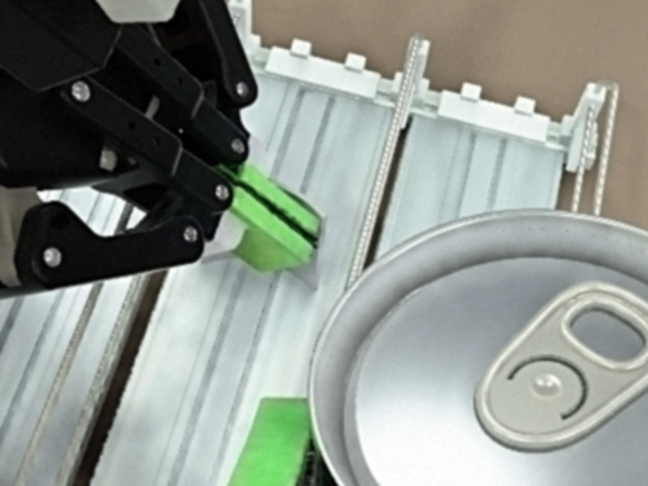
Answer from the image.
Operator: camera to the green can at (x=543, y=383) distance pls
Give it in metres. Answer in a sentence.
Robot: From the lens, the green can at (x=543, y=383) is about 0.126 m away.
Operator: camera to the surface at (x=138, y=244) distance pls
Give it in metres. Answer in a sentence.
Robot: From the lens, the surface at (x=138, y=244) is about 0.333 m away.
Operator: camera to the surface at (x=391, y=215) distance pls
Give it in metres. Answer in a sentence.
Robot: From the lens, the surface at (x=391, y=215) is about 0.463 m away.
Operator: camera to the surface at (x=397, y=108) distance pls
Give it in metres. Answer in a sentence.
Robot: From the lens, the surface at (x=397, y=108) is about 0.397 m away.
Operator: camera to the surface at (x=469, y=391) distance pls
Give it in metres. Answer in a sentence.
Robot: From the lens, the surface at (x=469, y=391) is about 0.128 m away.
